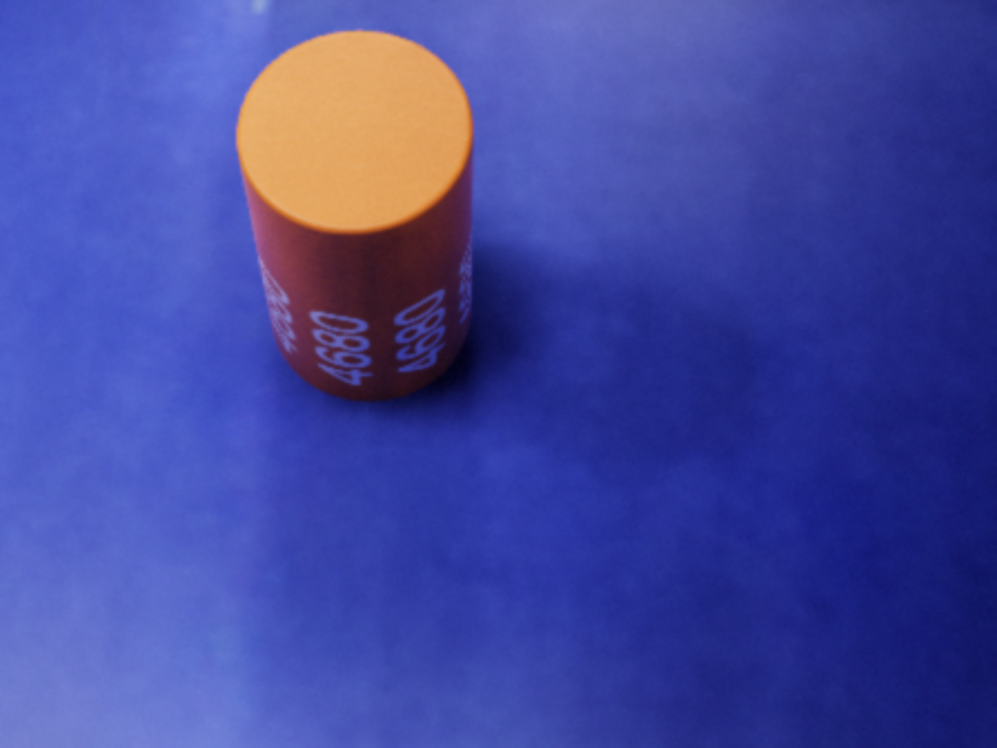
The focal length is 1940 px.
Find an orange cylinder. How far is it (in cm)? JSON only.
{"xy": [399, 263], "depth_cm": 36.3}
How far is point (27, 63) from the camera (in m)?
0.462
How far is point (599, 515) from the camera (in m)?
0.405
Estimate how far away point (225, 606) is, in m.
0.404
